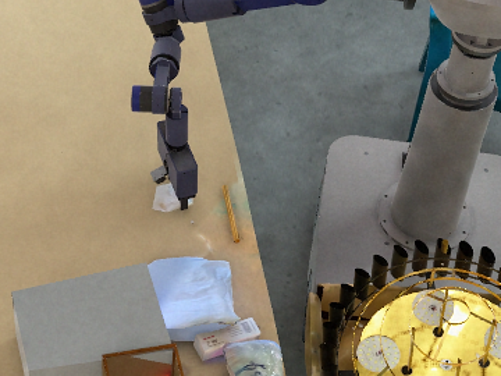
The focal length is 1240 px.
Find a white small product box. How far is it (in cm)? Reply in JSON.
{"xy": [208, 343], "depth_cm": 240.7}
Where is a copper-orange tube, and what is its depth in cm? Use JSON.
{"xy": [233, 220], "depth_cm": 263.8}
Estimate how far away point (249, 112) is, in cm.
397.5
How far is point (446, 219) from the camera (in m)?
3.193
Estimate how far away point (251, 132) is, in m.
3.917
